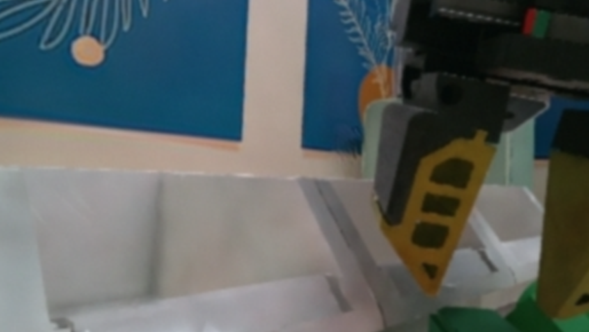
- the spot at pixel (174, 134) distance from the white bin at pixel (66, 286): 38.5 centimetres
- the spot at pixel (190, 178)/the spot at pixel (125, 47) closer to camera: the spot at pixel (190, 178)
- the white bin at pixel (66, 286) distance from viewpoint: 25.3 centimetres
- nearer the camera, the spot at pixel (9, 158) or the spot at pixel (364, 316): the spot at pixel (364, 316)
